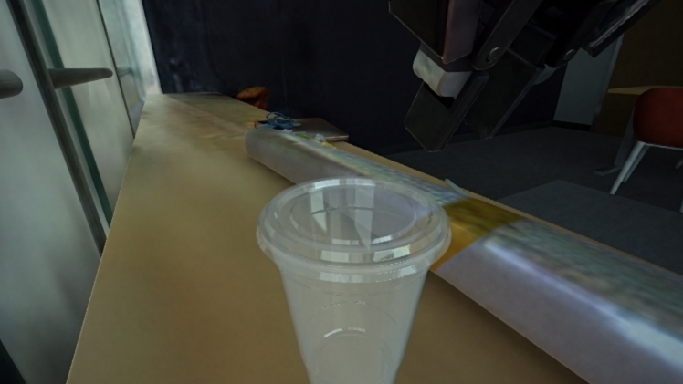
Find the depth of the surface at (605, 373). I need it in metres. Leave out the unit.
Answer:
0.146
What's the distance to the surface at (57, 80) from the camera position in metres? Leave out the unit.
Answer:
0.547
Not the pixel distance, the real one: how far is the surface at (290, 126) from the surface at (23, 38) in metres? Leave out the unit.
Answer:
0.523
For this image, determine the depth of the surface at (369, 161). I need it in metres. Leave out the unit.
Answer:
0.364
